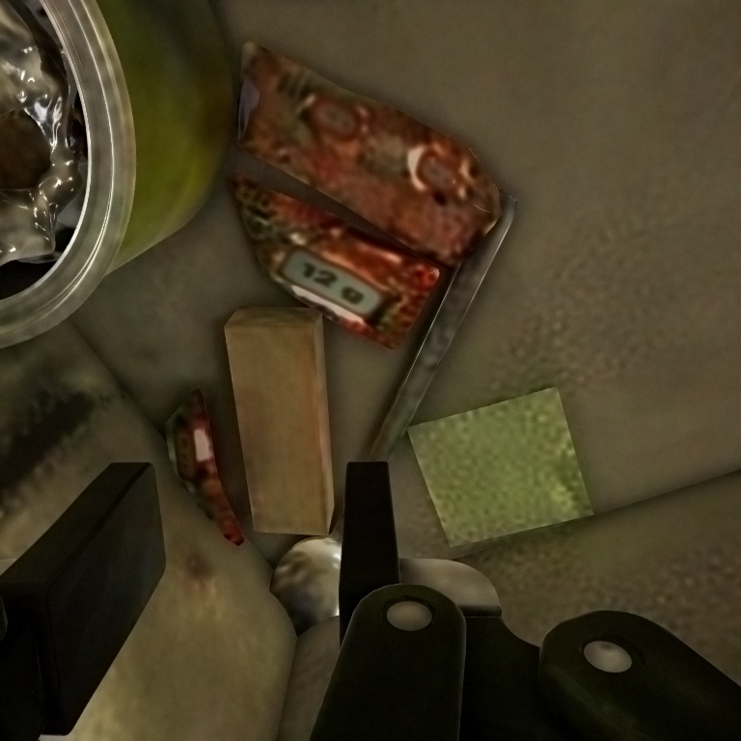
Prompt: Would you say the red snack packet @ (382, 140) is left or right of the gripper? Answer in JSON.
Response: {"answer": "right"}

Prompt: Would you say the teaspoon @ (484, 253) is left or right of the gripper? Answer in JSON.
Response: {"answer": "right"}

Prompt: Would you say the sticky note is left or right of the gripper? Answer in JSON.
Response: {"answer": "right"}

